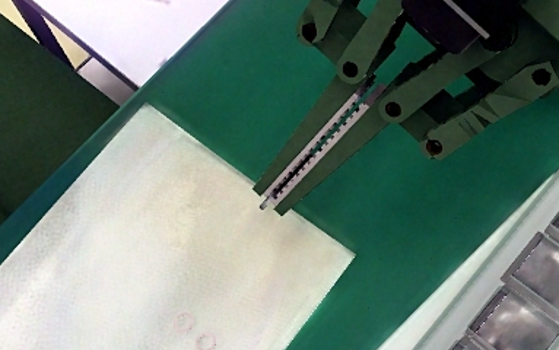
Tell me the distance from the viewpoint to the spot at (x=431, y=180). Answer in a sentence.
That's 38.0 cm.
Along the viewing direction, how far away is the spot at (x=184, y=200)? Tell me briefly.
Close to 38.5 cm.
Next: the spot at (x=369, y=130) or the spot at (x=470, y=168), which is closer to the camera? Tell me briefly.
The spot at (x=369, y=130), by the look of it.
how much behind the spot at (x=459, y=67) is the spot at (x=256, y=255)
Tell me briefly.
Roughly 10.8 cm farther from the camera.
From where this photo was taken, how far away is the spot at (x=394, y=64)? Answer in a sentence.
The camera is 40.9 cm from the spot at (x=394, y=64).
